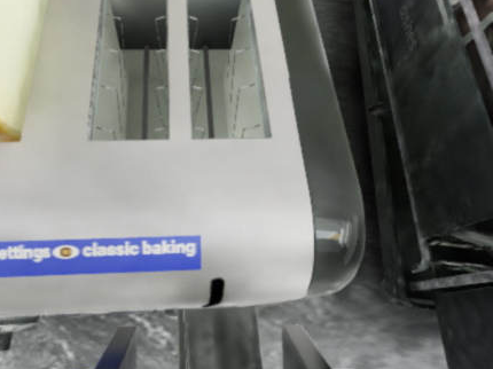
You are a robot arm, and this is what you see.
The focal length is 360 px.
The remaining forward travel before the fingers are even with the black dish rack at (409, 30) is 0.147 metres.
Relative to where the gripper currently aims, the black dish rack lies 0.174 metres right and 0.190 metres up.
Measured along the approach axis, the fingertips are short of the surface at (287, 210) by 0.011 metres.
Aligning the claw with the surface at (287, 210) in the gripper frame takes 0.033 metres right and 0.051 metres up.
In gripper coordinates, the offset from the fingertips to the surface at (201, 59) is 0.002 metres left, 0.176 metres up and 0.176 metres forward.
Measured at the fingertips, my distance to the surface at (484, 106) is 0.218 metres.
